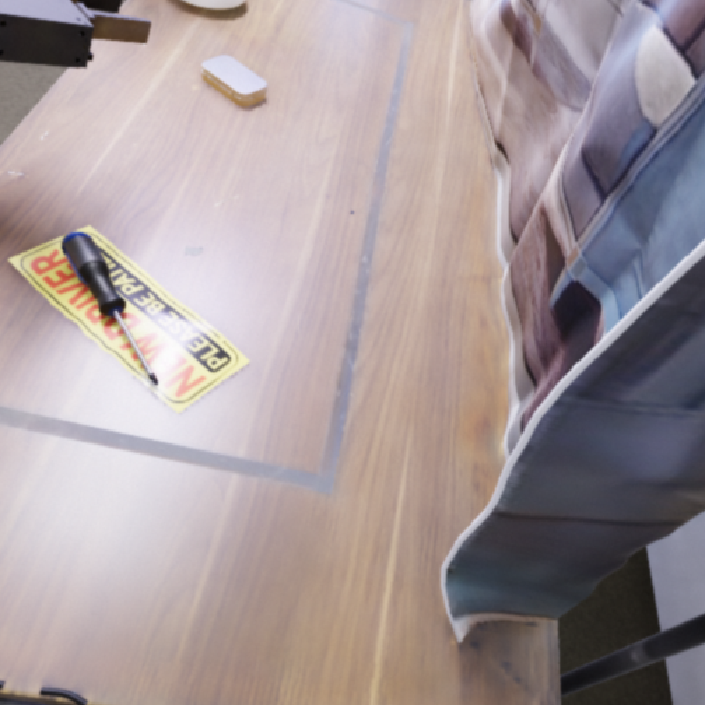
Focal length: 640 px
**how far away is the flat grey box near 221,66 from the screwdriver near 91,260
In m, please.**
I'd say 0.458 m.

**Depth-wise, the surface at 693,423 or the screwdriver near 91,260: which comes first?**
It looks like the surface at 693,423 is nearer.

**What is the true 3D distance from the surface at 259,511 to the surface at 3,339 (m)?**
Around 0.318 m.

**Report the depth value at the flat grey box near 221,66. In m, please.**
I'd estimate 1.029 m.

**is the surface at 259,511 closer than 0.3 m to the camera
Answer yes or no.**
No.

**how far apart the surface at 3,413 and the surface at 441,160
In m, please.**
Around 0.735 m.

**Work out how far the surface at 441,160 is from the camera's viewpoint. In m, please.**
1.062 m or so.

